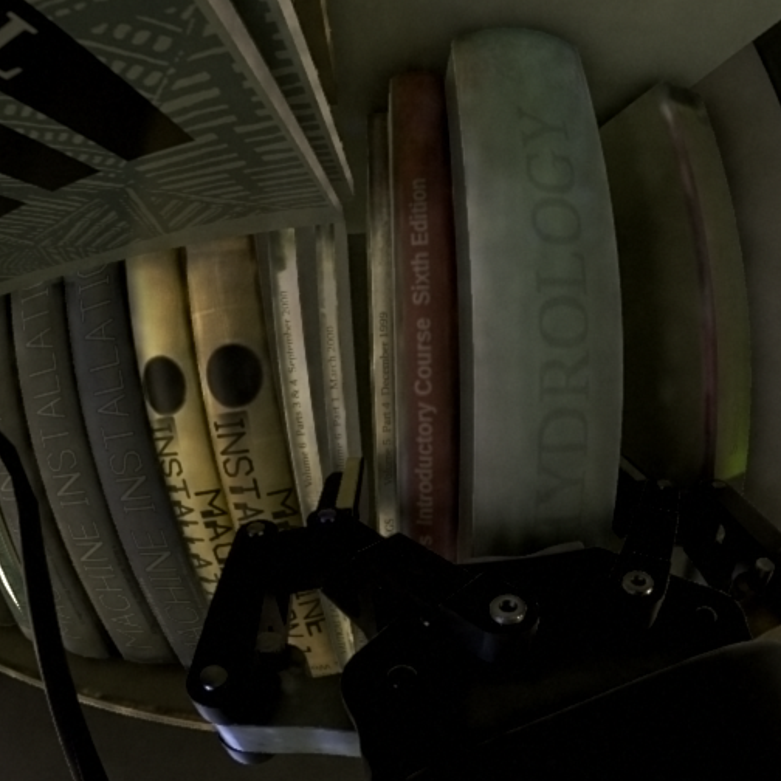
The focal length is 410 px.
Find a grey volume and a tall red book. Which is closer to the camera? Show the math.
Grey volume: pixel (67, 419), depth ≈ 14.4 cm
Tall red book: pixel (425, 355), depth ≈ 11.6 cm
Comparison: 11.6 < 14.4
Answer: tall red book
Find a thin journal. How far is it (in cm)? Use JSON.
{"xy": [335, 344], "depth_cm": 15.0}
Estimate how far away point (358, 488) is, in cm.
12.1
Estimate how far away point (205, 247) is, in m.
0.142
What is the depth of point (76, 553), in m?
0.148
